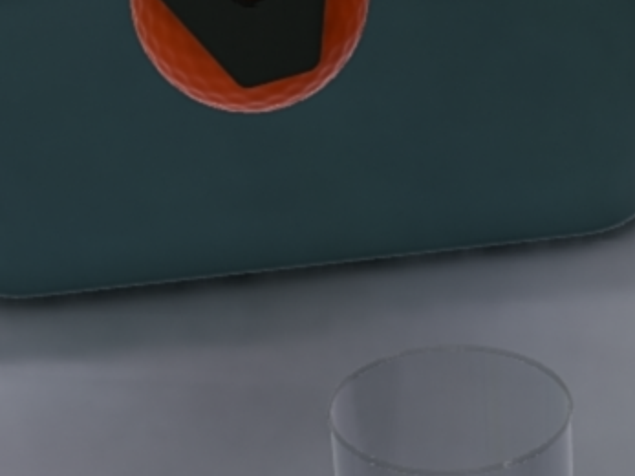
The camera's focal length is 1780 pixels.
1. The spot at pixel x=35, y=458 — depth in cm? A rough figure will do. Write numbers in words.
Fifty-nine centimetres
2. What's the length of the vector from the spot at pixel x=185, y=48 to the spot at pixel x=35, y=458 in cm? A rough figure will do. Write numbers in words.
Thirty-one centimetres
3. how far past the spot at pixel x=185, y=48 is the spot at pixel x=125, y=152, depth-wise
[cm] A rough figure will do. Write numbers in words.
Thirty-five centimetres
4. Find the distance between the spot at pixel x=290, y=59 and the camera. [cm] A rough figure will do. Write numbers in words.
Thirty centimetres
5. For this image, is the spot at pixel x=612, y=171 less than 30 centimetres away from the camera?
No
